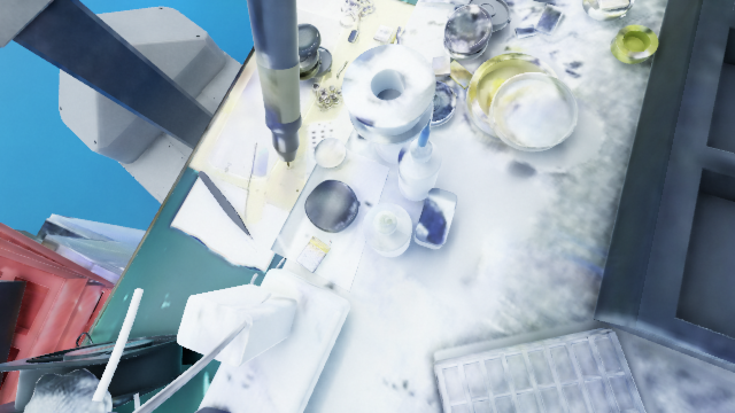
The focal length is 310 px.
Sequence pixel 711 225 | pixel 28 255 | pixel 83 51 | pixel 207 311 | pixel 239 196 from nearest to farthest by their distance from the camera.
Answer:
1. pixel 207 311
2. pixel 711 225
3. pixel 239 196
4. pixel 28 255
5. pixel 83 51

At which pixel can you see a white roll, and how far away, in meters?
[383, 86], 0.234 meters

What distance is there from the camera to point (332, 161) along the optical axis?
0.296 metres

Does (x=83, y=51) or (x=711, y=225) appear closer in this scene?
(x=711, y=225)

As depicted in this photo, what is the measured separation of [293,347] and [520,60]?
1.041 feet

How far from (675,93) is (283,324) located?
1.124ft

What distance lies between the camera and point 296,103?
304 millimetres

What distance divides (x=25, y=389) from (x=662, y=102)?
554 mm

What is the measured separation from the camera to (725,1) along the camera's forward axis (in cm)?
24.5

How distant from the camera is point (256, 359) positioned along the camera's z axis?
234 millimetres

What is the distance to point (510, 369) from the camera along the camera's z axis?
0.789 feet

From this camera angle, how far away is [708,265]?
234 mm

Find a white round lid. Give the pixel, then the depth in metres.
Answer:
(538, 110), 0.274 metres

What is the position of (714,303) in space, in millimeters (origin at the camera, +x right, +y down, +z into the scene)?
(256, 71, 228)

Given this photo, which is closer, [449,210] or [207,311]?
[207,311]

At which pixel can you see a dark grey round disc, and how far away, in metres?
[332, 207], 0.282 metres

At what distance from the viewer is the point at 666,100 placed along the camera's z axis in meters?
0.246

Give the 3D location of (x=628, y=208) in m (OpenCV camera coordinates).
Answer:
(0.208, 0.001, 0.247)

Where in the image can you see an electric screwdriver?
[278,108]

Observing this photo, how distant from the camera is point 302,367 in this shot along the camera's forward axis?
229 millimetres

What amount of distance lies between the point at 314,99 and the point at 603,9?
0.317m
